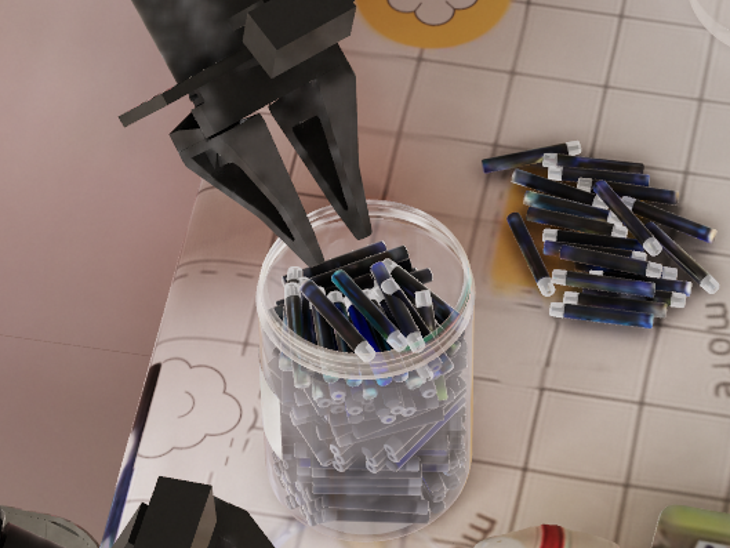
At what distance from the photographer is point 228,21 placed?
1966mm

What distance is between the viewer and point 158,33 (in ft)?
6.542

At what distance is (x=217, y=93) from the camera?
77.56 inches

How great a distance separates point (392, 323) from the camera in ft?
6.675

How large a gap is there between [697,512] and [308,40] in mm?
330

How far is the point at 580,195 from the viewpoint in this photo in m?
2.237

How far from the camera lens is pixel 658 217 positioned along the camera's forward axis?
87.74 inches

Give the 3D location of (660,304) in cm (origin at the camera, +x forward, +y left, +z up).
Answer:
(219.4, -14.5, -1.5)

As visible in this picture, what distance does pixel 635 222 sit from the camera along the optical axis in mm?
2216

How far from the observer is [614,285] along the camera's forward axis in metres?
2.194

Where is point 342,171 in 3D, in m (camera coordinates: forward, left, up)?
(2.004, 0.010, 0.046)

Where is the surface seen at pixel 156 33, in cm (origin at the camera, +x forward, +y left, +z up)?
(199.5, 9.3, 10.7)

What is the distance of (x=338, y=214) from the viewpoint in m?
2.031
